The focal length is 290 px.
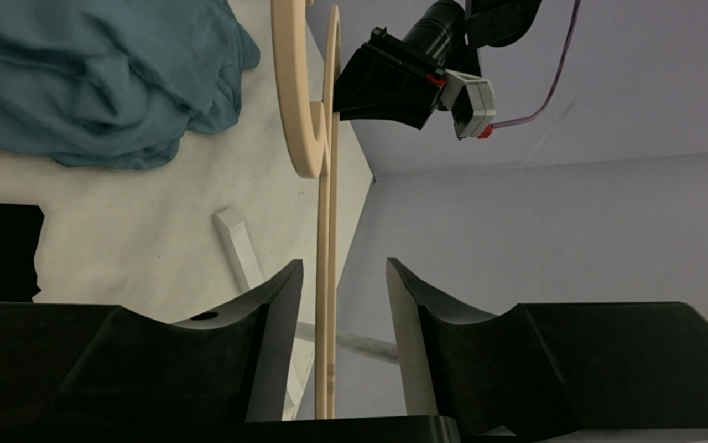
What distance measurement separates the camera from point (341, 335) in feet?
1.26

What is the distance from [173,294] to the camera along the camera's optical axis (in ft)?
1.13

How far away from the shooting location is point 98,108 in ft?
0.72

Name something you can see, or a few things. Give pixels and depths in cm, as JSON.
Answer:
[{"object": "clothes rack", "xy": [229, 232], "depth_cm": 38.9}, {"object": "beige hanger", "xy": [313, 157], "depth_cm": 10.5}]

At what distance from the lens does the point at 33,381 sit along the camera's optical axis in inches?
1.09

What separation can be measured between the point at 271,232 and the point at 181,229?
0.518ft

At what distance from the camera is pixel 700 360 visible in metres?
0.03

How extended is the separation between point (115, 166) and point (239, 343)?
11.90 inches

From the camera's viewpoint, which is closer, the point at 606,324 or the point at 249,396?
the point at 606,324

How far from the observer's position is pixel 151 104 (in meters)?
0.24

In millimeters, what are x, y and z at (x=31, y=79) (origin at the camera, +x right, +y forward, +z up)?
(-220, 196, 97)

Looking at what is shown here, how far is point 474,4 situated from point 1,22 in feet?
1.41

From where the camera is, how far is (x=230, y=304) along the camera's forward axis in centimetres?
8.4

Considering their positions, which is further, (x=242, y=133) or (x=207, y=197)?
(x=242, y=133)

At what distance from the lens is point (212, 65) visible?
27.8cm

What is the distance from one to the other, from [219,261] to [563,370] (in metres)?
0.43

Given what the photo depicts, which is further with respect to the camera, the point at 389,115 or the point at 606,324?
the point at 389,115

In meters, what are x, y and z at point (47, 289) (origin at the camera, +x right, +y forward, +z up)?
(-0.264, 0.247, -0.058)
